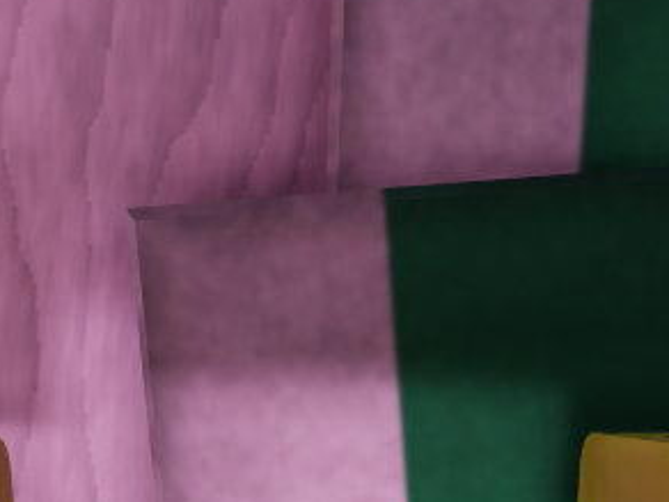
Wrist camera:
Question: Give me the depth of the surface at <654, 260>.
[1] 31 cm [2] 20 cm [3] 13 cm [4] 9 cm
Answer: [4]

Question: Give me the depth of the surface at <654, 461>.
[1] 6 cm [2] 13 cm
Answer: [1]

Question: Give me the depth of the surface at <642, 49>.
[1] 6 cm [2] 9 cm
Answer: [2]

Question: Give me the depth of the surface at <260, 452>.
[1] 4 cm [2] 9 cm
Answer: [2]

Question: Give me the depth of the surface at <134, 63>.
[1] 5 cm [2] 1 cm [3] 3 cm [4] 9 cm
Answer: [4]

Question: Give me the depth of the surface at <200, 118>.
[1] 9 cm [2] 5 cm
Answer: [1]

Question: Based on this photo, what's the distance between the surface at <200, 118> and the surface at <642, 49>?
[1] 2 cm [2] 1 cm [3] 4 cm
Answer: [3]

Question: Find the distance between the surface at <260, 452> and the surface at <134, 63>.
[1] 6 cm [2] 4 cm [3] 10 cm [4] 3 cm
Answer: [2]

